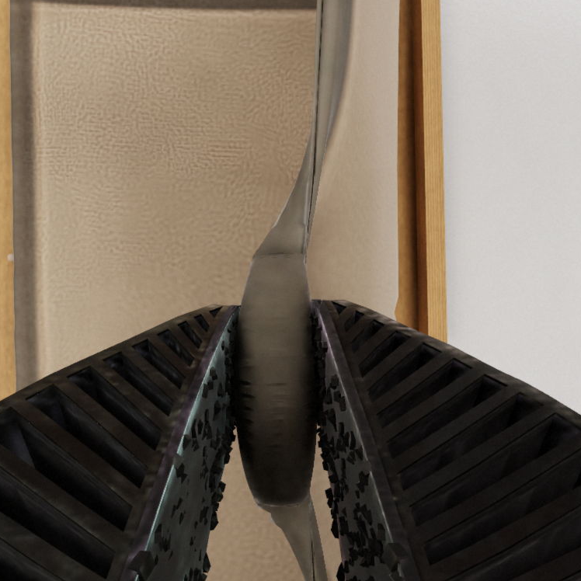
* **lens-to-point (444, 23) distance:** 26.4 centimeters
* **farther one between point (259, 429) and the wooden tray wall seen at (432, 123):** the wooden tray wall seen at (432, 123)
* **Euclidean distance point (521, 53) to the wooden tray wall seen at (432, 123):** 6.8 centimeters
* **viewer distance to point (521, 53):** 26.4 centimeters
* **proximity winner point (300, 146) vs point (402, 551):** point (402, 551)
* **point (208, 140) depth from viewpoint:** 24.9 centimeters
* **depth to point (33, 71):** 25.0 centimeters
